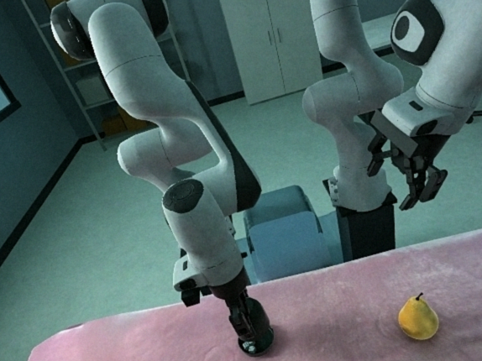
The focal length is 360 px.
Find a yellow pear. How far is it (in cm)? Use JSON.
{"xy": [412, 315], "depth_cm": 68.9}
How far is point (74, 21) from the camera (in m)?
0.628
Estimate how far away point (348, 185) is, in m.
1.033
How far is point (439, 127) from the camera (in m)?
0.508
